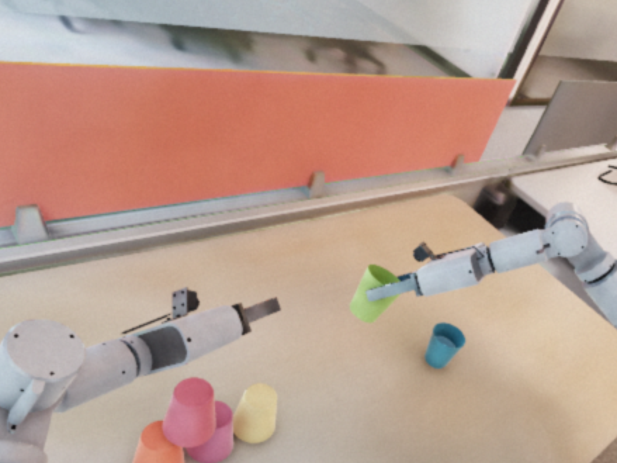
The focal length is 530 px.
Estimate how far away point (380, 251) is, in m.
1.445
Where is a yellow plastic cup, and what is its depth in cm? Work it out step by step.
Position in the image: (256, 410)
Opposite edges: (255, 384), (255, 443)
Span in pixels = 443 - 384 = 59 px
Actual span ≈ 10.2 cm
Distance from the camera = focal length × actual span / span in pixels = 530 × 10.2 / 59 = 91.6 cm
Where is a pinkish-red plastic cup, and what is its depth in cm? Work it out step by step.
Position in the image: (187, 403)
Opposite edges: (189, 378), (189, 447)
Span in pixels = 447 - 378 = 69 px
Actual span ≈ 10.1 cm
Distance from the camera = focal length × actual span / span in pixels = 530 × 10.1 / 69 = 77.6 cm
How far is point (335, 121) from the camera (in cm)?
133.8
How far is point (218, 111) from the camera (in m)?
1.108
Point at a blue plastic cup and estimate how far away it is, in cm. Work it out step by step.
Position in the image: (442, 349)
Opposite edges: (427, 361), (456, 326)
Span in pixels = √((456 - 427)² + (361 - 326)²) = 45 px
Actual span ≈ 10.2 cm
Distance from the camera = focal length × actual span / span in pixels = 530 × 10.2 / 45 = 120.1 cm
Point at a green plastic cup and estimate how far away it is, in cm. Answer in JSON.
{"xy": [360, 311], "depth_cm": 91.8}
